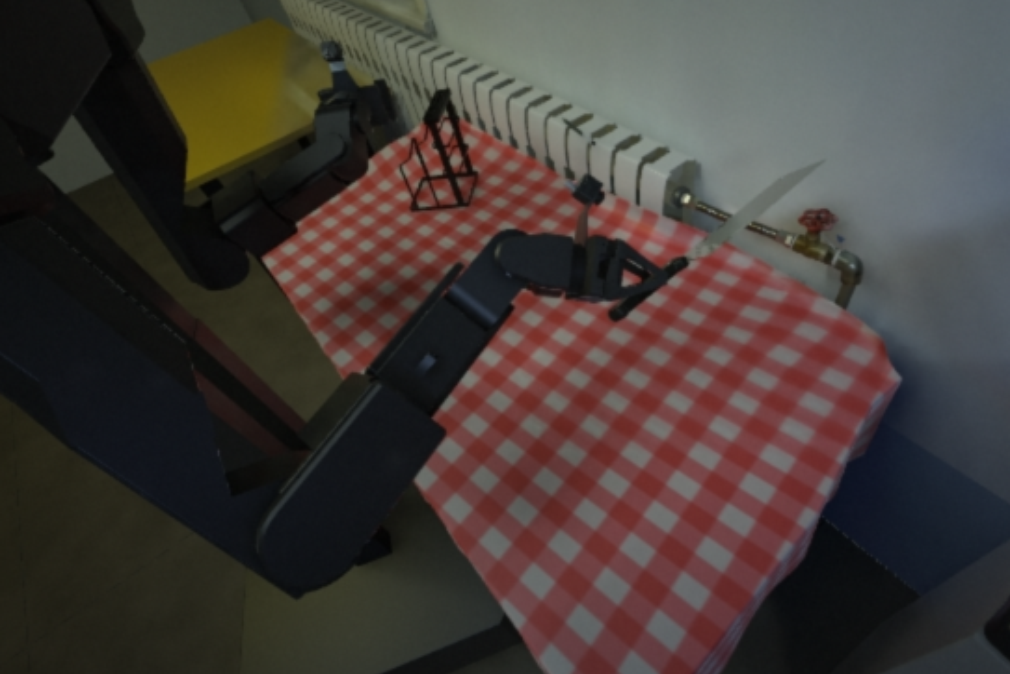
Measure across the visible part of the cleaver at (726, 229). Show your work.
Actual span ~ 22.4 cm
Edges: (668, 273), (816, 162)
Span in pixels = sqrt((816 - 668)**2 + (273 - 162)**2) = 185 px
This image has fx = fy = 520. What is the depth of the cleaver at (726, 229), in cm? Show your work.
Distance from the camera = focal length * actual span / span in pixels = 520 * 22.4 / 185 = 63.0 cm
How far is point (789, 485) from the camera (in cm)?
65.9
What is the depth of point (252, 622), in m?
1.134
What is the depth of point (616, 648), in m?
0.572
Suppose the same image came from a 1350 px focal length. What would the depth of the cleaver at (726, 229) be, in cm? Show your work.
Distance from the camera = focal length * actual span / span in pixels = 1350 * 22.4 / 185 = 163.5 cm
